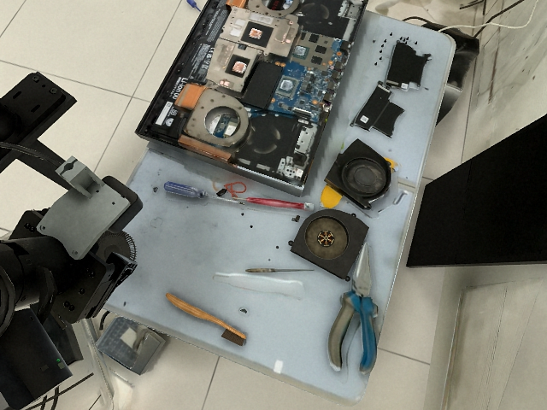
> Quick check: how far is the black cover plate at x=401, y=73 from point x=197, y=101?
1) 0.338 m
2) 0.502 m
1)
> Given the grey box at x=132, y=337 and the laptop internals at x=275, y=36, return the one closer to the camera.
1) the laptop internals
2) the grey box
1)
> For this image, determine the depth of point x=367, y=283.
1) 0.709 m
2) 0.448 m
2)
